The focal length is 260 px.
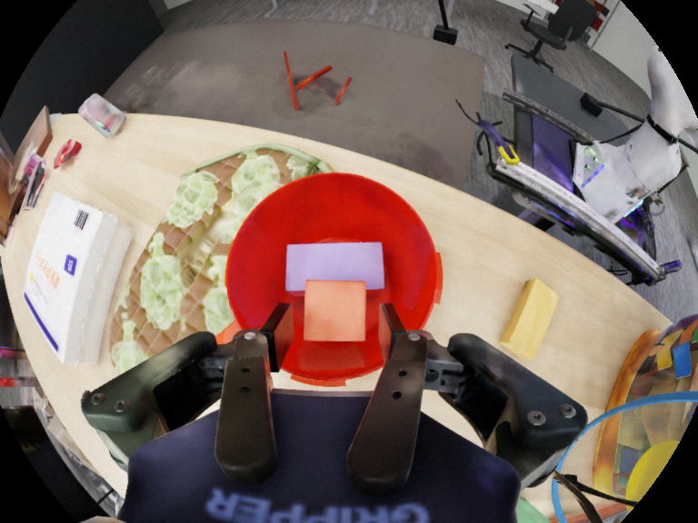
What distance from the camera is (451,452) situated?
0.041 meters

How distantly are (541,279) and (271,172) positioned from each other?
0.305m

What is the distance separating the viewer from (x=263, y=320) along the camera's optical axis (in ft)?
0.616

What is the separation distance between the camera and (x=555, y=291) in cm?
22.4

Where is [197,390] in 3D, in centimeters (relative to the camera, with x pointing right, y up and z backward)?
(-5.9, -5.1, -8.1)

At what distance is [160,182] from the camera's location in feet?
0.926

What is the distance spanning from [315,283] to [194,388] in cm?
9.0

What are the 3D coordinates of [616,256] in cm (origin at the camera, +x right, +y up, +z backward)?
(61.0, 1.1, -36.7)

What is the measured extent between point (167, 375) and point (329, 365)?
125 millimetres

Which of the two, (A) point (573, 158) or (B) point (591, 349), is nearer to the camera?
(B) point (591, 349)

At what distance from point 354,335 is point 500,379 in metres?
0.094

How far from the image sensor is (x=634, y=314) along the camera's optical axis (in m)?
0.205

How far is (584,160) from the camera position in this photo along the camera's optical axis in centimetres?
39.0

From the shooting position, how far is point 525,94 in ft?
1.608

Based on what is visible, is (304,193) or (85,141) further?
(85,141)

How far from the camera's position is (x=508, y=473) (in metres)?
0.032

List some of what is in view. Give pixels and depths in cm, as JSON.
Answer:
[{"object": "yellow block", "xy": [524, 318], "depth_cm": 20.1}, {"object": "red block", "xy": [341, 313], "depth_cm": 14.9}, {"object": "white box", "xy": [93, 237], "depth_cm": 19.7}]
